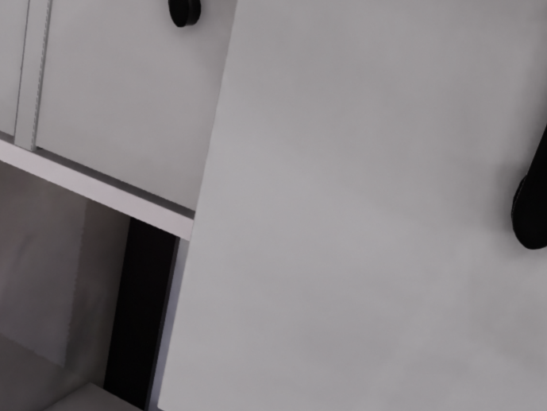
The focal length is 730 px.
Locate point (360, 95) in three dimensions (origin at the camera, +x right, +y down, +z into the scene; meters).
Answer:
(0.021, -0.026, 0.170)

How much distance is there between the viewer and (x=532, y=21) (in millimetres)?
148

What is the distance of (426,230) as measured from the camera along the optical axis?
0.169 meters

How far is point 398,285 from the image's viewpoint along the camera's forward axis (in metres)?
0.175

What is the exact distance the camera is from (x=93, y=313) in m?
1.035

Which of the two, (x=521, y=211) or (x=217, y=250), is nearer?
(x=521, y=211)

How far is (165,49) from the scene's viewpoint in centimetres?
36.4

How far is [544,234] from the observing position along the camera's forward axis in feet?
0.478

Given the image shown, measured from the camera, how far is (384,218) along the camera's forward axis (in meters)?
0.173

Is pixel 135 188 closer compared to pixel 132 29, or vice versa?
pixel 132 29

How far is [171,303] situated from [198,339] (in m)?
0.854

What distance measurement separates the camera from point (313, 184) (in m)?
0.180

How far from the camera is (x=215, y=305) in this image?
0.202 meters

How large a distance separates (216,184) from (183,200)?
7.36 inches

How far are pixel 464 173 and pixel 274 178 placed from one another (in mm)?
49

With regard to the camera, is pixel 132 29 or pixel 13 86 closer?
pixel 132 29

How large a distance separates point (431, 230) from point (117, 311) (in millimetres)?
962

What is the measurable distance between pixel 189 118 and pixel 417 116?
0.216 m

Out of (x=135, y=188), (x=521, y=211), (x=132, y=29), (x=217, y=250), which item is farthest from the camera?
(x=135, y=188)

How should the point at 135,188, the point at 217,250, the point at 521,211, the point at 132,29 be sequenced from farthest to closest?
the point at 135,188 → the point at 132,29 → the point at 217,250 → the point at 521,211

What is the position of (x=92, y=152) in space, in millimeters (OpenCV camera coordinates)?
(-97, -29, 399)

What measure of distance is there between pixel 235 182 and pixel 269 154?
13mm

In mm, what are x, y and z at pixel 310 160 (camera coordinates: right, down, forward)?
(9, -11, 179)
